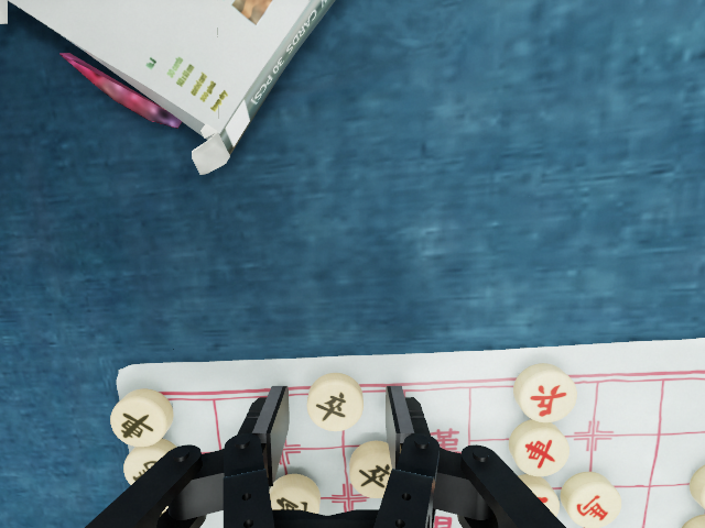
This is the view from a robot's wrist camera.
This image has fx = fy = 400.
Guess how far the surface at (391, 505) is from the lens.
Approximately 0.104 metres

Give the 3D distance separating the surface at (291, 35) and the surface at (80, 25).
Approximately 0.072 metres

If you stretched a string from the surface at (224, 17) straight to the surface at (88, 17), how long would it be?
Approximately 0.046 metres

